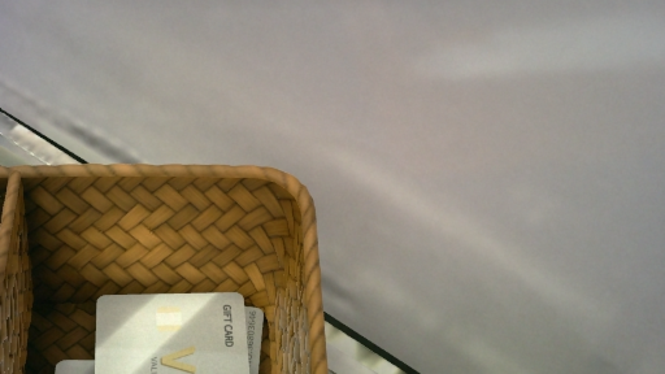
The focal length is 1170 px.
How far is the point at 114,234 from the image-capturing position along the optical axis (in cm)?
41.9

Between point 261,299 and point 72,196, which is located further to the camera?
point 261,299

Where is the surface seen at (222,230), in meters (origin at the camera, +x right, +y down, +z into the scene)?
(-0.040, 0.016, 0.422)

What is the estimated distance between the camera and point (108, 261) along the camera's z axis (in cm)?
42.6

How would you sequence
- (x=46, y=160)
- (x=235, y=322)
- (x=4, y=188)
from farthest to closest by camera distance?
(x=46, y=160)
(x=235, y=322)
(x=4, y=188)

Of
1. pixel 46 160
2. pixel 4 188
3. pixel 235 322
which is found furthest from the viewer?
pixel 46 160

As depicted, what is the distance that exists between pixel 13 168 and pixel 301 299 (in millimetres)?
110

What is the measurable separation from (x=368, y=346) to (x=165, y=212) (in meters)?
0.151

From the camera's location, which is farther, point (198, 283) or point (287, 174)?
point (198, 283)

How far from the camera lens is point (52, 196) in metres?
0.407

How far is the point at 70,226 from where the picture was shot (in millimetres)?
416

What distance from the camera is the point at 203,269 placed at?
17.04 inches

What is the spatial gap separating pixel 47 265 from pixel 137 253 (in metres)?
0.033

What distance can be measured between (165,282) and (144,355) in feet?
0.103

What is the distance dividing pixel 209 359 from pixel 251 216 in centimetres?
5.3

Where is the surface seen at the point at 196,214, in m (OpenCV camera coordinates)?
(-0.048, 0.010, 0.417)

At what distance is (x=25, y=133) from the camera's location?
54.9cm

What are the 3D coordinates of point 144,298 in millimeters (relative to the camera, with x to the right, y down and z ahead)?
(-69, 41, 433)

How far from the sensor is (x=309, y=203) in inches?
15.75

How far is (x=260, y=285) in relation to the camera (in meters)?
0.435

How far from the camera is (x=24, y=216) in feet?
1.346

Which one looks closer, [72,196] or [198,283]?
[72,196]
